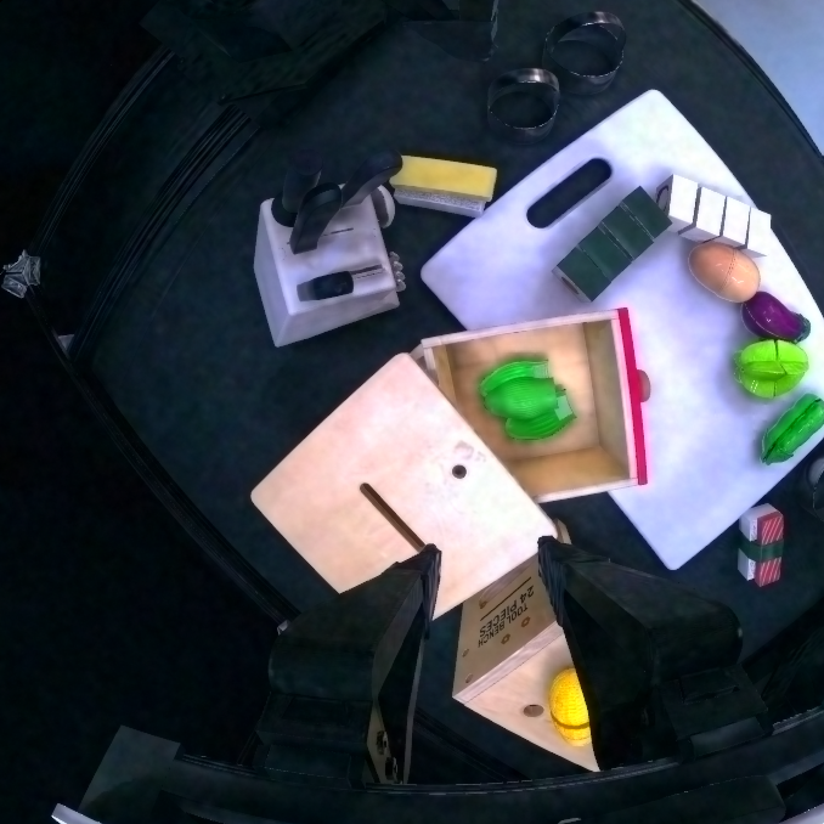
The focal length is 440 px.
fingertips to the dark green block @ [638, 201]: Right: 5 inches, up: 6 inches and forward: 8 inches.
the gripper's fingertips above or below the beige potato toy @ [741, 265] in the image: Below.
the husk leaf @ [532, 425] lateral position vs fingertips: Right: 2 inches.
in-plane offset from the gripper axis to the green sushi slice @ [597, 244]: Right: 3 inches and up: 4 inches.
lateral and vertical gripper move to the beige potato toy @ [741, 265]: Right: 8 inches and up: 4 inches.
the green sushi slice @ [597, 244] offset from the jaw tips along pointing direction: 8 inches.
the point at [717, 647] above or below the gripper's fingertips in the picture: Below.
